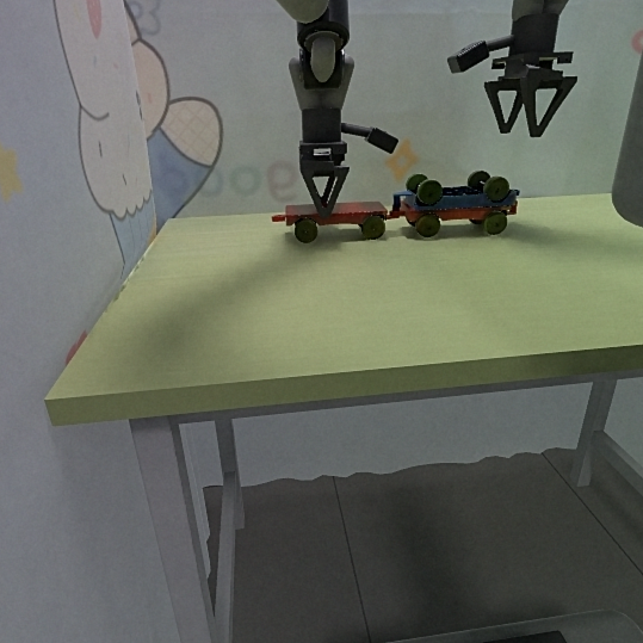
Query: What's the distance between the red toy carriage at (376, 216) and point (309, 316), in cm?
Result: approximately 29.1 centimeters
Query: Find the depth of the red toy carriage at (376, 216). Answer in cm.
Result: approximately 70.4 centimeters
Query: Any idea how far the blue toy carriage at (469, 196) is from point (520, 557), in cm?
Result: approximately 82.8 centimeters
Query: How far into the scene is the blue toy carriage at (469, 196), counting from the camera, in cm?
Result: approximately 69.3 centimeters
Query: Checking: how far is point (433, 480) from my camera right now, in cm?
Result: approximately 128.1 centimeters
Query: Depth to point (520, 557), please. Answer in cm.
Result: approximately 106.6 centimeters
